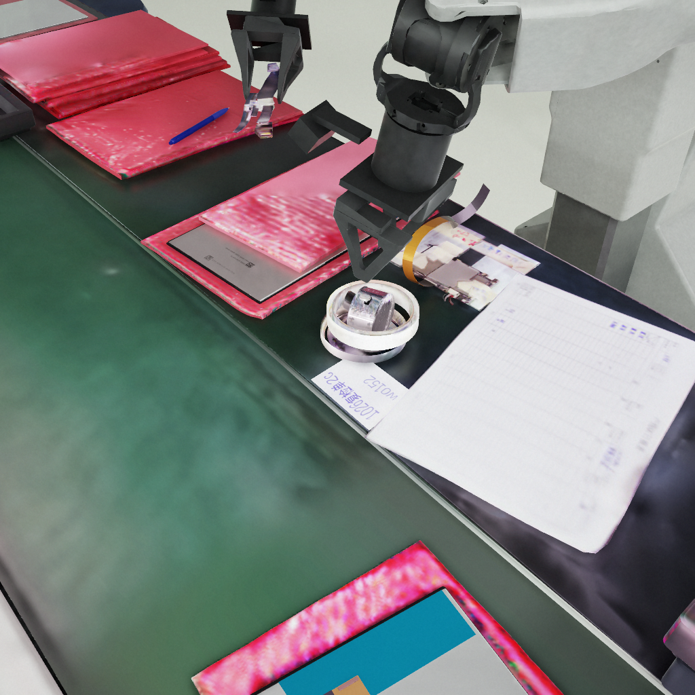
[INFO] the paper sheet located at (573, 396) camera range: 72.1 cm
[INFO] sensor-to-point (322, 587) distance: 58.2 cm
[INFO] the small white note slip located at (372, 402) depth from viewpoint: 71.2 cm
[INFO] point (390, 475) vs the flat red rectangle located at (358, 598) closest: the flat red rectangle located at (358, 598)
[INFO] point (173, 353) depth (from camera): 77.2 cm
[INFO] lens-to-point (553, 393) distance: 72.2 cm
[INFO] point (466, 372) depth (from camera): 73.9 cm
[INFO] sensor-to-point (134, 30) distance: 129.0 cm
